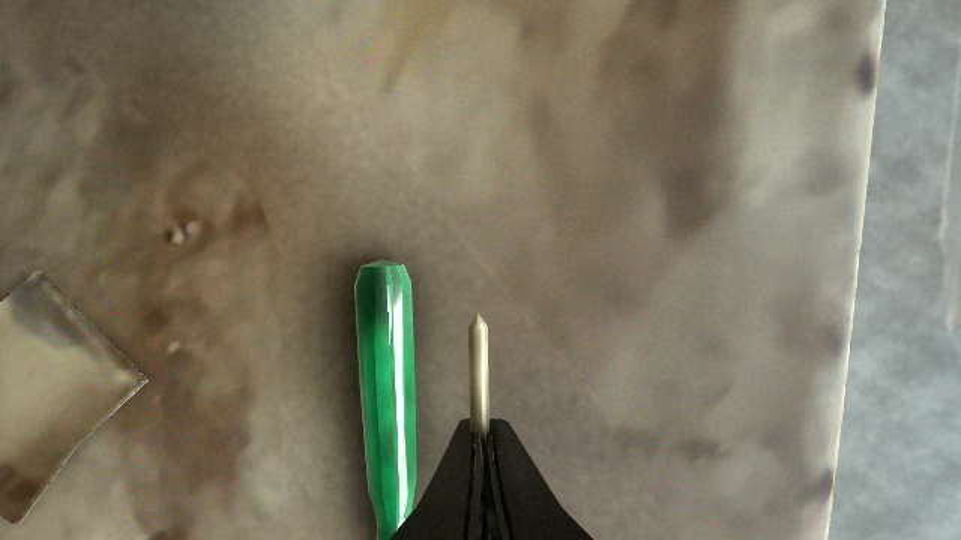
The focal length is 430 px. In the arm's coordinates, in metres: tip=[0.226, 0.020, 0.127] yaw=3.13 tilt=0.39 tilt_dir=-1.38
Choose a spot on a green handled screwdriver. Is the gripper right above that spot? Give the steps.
Green handled screwdriver: at (397, 375)
Going straight down, the gripper lands at: (488, 378)
Error right in the image ≈ -0.028 m
Error up in the image ≈ 0.005 m
Image right, in the arm's axes = (cos(yaw), sin(yaw)) = (cos(3.13), sin(3.13)) = (-1.000, 0.012)
Image up, in the arm's axes = (-sin(yaw), cos(yaw)) = (-0.012, -1.000)
Move = error right × image right + error up × image up = -0.028 × (-1.000, 0.012) + 0.005 × (-0.012, -1.000) = (0.028, -0.005) m
Target = tip + move = (0.226, 0.020) + (0.028, -0.005) = (0.254, 0.015) m
Distance to move = √(0.028² + (-0.005)²) = 0.028 m
Lined up (within 0.02 m)? 0.028 ≥ 0.02, so no
